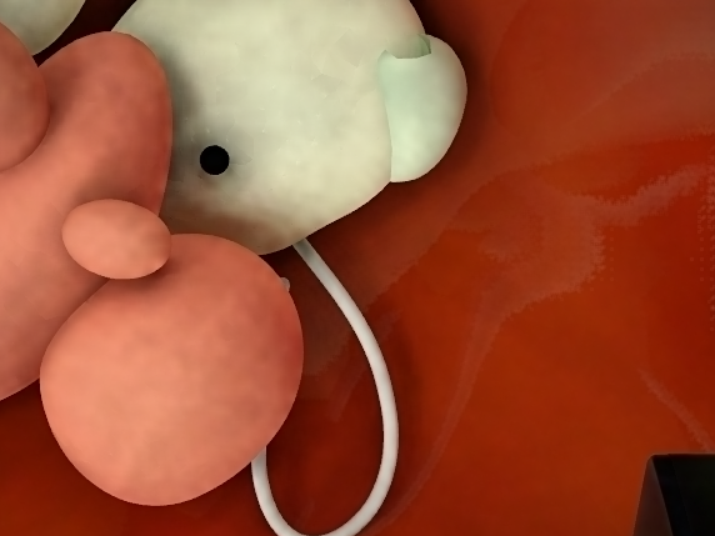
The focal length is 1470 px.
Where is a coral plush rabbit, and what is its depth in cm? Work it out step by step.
Pixel: (31, 205)
Edges: (103, 490), (105, 31)
Size in pixels = √((105 - 103)² + (490 - 31)²) = 459 px
Actual size ≈ 5.5 cm
Depth = focal length × actual size / size in pixels = 1470 × 5.5 / 459 = 17.6 cm
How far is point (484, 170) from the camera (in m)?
0.199
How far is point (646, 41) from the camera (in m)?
0.163
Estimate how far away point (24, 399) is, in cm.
22.5
